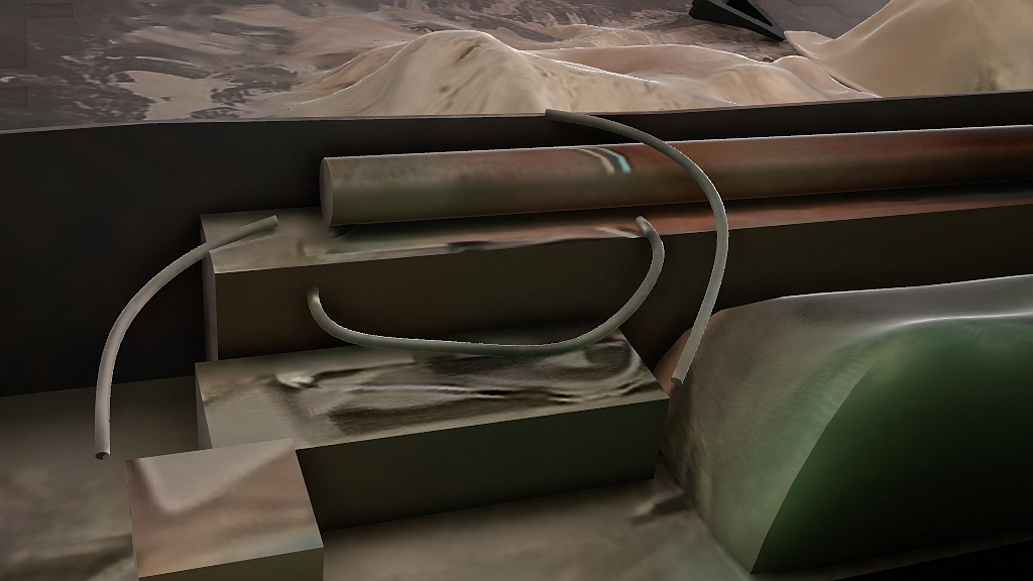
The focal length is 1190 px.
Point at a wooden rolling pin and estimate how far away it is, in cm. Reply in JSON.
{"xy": [583, 184], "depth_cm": 46.0}
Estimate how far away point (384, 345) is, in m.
0.417
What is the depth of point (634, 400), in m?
0.427
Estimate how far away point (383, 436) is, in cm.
39.6
